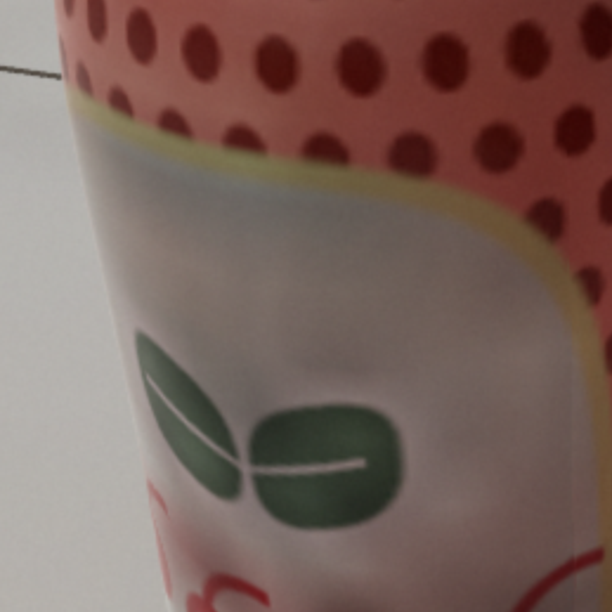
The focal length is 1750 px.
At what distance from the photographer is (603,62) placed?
13.8cm

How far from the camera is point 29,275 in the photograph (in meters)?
0.41

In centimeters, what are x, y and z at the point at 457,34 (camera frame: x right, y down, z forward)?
(1.2, -2.1, 13.3)

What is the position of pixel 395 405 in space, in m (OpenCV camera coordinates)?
(0.008, 0.008, 0.149)

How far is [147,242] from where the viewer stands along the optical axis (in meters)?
0.15

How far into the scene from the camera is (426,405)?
0.15 meters

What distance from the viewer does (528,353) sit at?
5.82 inches

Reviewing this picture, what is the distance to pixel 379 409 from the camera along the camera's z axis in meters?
0.15

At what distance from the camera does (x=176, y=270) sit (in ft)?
0.50

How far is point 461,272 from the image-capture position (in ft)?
0.47

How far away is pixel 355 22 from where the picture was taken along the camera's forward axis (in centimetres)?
13.3
